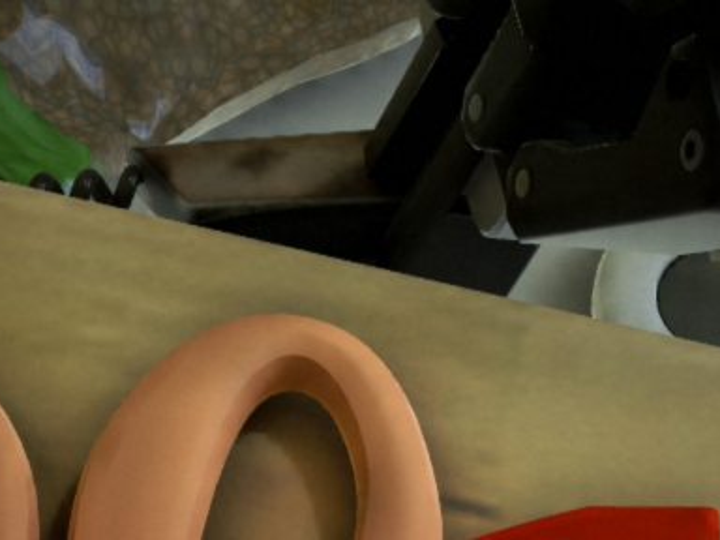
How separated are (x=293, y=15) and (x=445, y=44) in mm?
136

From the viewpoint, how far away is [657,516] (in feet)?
1.23

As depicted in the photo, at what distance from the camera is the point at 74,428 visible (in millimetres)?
385

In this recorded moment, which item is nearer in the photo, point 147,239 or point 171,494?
point 171,494

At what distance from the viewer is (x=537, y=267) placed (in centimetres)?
63.9

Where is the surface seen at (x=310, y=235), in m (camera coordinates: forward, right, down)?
(0.515, -0.007, -0.005)

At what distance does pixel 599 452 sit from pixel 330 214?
137 millimetres

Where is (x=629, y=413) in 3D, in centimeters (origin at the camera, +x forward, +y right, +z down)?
(39.0, 3.1, 1.6)

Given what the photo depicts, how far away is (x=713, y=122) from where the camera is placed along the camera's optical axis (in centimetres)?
42.0

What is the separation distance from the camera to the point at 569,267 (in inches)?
25.15

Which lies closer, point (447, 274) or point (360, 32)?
point (447, 274)

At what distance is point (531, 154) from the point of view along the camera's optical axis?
18.30 inches

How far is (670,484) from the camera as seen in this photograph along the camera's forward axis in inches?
15.12

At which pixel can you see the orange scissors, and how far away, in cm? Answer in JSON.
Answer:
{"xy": [164, 465], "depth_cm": 37.0}

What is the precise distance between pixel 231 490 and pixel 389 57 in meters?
0.29

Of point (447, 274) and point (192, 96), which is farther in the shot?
point (192, 96)

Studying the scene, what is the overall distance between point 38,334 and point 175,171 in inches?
5.03

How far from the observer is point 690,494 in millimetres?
384
